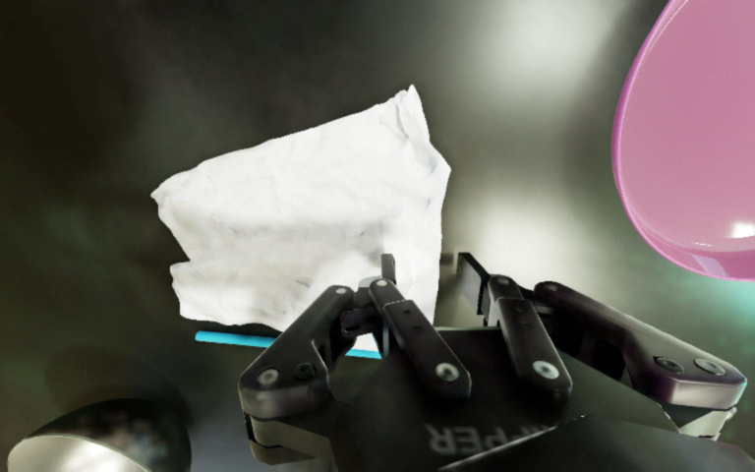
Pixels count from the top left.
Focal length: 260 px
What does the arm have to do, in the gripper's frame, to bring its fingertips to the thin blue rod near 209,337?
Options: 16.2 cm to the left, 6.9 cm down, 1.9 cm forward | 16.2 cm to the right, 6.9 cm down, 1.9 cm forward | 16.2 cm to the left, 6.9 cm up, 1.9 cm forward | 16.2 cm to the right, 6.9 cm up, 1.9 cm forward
16.2 cm to the left, 6.9 cm down, 1.9 cm forward
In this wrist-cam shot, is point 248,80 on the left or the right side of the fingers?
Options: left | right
left
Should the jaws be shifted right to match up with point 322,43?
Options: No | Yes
No
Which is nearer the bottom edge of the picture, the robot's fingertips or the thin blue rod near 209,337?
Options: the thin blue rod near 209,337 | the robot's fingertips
the thin blue rod near 209,337
